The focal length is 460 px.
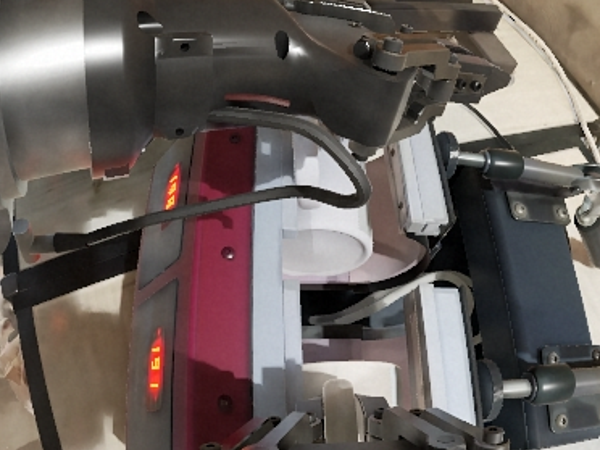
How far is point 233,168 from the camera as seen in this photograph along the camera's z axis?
27.6cm

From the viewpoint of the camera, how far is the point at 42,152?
0.359ft

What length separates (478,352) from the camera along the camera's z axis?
0.372 metres

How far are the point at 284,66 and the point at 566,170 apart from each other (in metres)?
0.267

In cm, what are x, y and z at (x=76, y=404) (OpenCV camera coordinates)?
(-19.3, 14.5, 33.3)

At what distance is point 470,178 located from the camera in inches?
14.12

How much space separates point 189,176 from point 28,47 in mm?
195

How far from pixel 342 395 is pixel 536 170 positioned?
8.72 inches

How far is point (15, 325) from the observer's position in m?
0.766

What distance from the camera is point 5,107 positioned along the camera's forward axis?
9.5cm

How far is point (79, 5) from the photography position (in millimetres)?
100

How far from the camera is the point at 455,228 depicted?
43.6 cm

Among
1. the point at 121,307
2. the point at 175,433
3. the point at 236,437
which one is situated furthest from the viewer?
the point at 121,307

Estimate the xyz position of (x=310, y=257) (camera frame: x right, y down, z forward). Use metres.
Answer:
(0.008, 0.023, 0.328)

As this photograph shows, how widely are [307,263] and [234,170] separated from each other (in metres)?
0.099

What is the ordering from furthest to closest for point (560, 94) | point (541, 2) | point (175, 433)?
point (541, 2) → point (560, 94) → point (175, 433)

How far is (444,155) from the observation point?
29.2cm

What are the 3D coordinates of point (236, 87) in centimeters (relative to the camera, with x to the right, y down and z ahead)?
(-1.9, -4.1, 13.2)

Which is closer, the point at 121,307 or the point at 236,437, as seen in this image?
the point at 236,437

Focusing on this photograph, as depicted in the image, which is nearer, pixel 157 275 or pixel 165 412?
pixel 165 412

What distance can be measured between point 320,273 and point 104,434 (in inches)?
8.82

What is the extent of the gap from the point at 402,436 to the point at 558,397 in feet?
0.496
